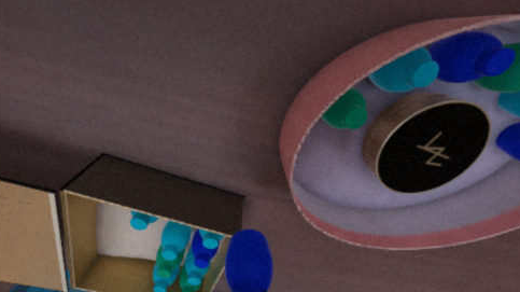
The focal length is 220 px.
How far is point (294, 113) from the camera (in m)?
0.154
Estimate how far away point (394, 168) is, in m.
0.165
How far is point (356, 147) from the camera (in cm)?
18.5
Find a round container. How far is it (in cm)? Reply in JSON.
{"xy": [432, 133], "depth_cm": 14.9}
